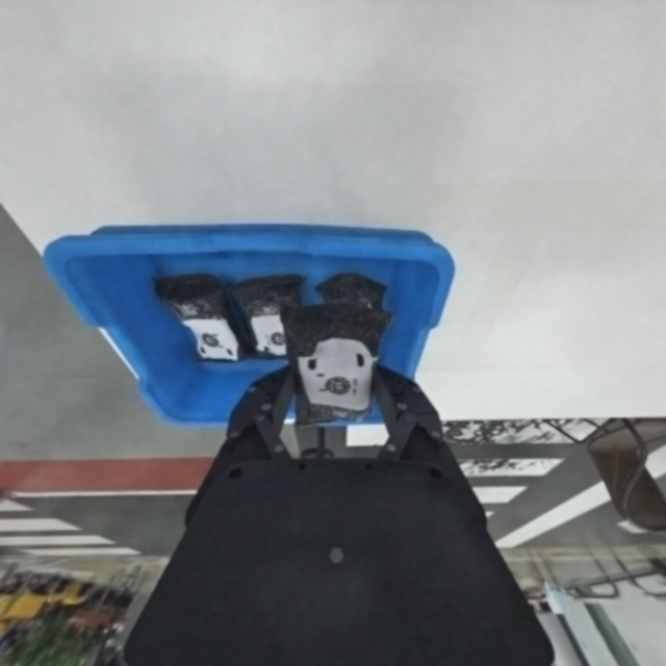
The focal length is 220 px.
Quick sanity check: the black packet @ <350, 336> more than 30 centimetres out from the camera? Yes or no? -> No
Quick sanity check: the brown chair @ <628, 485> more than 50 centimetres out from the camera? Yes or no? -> Yes
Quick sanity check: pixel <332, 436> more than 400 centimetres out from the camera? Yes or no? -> No
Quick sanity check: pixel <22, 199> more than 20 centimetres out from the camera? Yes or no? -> Yes
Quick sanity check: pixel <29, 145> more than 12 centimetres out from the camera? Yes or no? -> Yes
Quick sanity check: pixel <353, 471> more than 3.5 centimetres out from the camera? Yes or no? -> Yes
